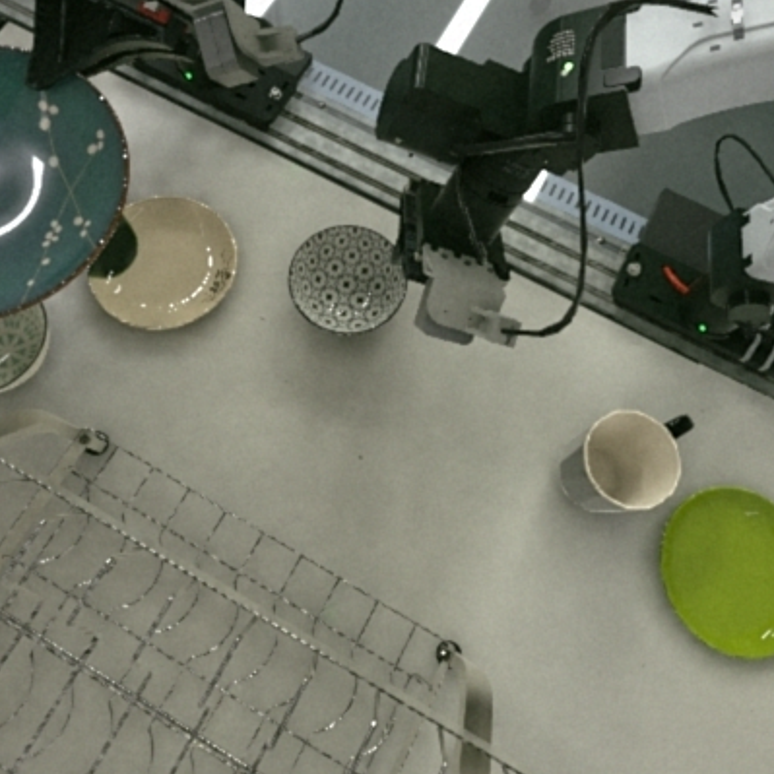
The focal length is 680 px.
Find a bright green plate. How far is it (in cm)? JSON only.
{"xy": [757, 586], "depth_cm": 65.0}
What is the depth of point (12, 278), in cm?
47.2
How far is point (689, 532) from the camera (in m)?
0.66
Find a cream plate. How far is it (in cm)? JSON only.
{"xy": [171, 255], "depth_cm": 71.9}
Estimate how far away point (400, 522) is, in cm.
65.1
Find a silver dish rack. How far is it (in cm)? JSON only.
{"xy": [474, 773], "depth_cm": 39.3}
